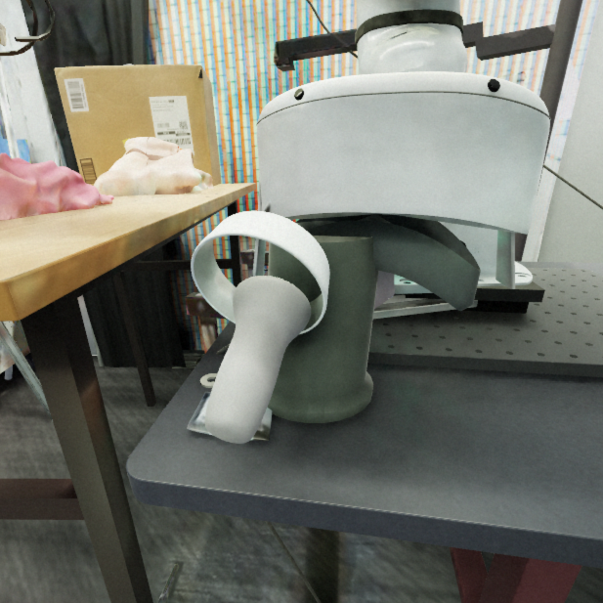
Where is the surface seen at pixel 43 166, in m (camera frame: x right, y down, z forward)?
(-0.349, -0.180, 0.479)

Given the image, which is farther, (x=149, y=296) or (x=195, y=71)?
(x=149, y=296)

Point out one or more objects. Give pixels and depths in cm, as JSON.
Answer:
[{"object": "pink cloth", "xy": [62, 190], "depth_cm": 49.6}, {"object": "white rounded casing", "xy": [472, 126], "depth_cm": 19.8}, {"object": "controller", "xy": [266, 313], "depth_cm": 20.0}]

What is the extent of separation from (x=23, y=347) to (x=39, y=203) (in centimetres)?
153.4

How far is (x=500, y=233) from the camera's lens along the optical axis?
0.29 m

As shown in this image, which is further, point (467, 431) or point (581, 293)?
point (581, 293)

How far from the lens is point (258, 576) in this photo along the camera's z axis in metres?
0.84

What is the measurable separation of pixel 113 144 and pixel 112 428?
1035 mm

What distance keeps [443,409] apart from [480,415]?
0.03m

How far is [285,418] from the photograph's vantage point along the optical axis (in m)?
0.26

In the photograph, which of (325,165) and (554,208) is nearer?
(325,165)

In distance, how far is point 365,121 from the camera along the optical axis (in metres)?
0.21

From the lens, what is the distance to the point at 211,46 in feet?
4.57

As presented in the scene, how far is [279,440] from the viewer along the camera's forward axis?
245 millimetres

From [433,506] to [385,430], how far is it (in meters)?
0.06

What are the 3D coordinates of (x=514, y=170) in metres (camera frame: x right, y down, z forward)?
(0.113, -0.069, 0.204)

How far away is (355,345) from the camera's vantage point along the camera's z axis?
25.9cm

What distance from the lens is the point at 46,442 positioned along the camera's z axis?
1287 millimetres
